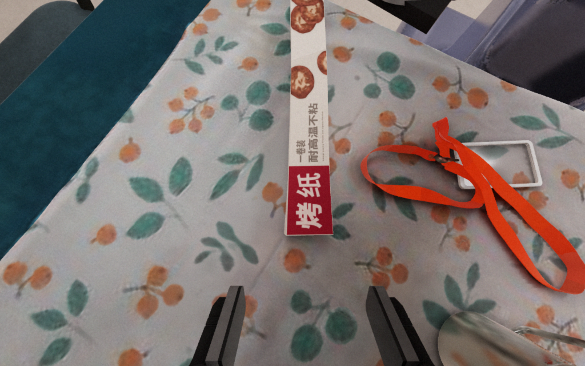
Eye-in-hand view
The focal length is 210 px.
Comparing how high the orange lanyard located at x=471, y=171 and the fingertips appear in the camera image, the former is higher.
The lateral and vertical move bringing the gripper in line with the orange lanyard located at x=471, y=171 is 0.193 meters to the right and 0.026 meters up.
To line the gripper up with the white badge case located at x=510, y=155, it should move 0.256 meters to the right and 0.038 meters up.
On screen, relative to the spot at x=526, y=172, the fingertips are lower.
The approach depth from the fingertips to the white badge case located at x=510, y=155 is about 0.157 meters.
